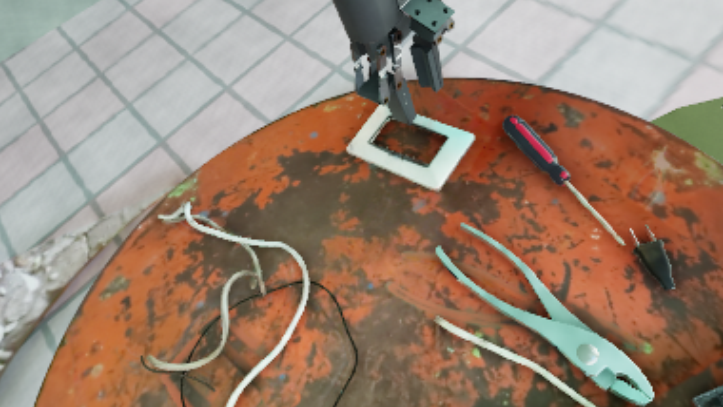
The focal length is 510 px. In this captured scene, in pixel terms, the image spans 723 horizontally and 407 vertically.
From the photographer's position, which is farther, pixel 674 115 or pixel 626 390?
pixel 674 115

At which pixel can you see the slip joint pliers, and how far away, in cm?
(596, 362), 37.8 cm

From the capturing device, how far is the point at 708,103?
880 mm

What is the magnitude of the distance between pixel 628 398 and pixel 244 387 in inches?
11.89

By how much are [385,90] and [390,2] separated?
7.7 cm

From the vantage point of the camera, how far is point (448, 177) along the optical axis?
50.9 centimetres

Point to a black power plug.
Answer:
[651,250]

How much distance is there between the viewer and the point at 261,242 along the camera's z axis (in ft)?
1.722

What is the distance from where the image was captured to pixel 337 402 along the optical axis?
0.430m

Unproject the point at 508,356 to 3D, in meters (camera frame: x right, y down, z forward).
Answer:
(0.115, 0.119, 0.405)

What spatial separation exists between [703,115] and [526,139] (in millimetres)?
588

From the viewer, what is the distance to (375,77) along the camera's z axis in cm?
45.9

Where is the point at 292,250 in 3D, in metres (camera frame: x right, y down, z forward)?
(-0.069, 0.046, 0.513)

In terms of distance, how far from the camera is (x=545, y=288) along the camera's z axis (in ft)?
1.385

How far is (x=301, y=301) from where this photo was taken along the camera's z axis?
47.7 cm

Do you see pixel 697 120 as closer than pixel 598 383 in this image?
No

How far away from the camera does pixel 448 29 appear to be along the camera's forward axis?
47.2 cm

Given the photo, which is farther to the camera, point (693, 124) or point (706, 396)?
point (693, 124)

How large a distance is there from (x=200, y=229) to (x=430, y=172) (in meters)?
0.247
